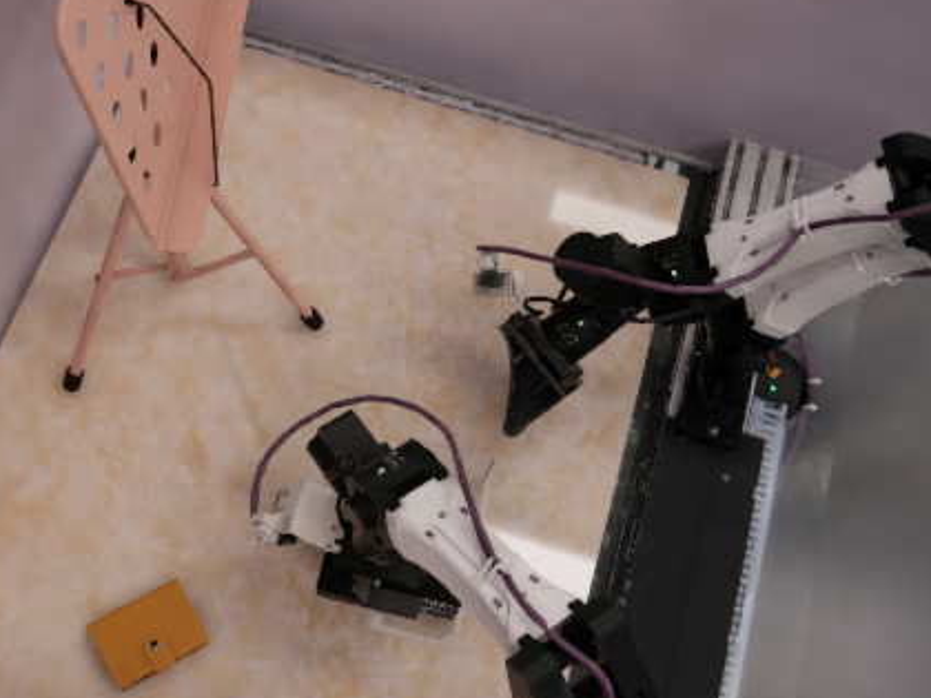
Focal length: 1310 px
Of the pair the brown card holder at (125, 654) and the pink folding stand at (207, 12), the one farther out is the brown card holder.
The span of the brown card holder at (125, 654) from edge to edge is 0.10 m.
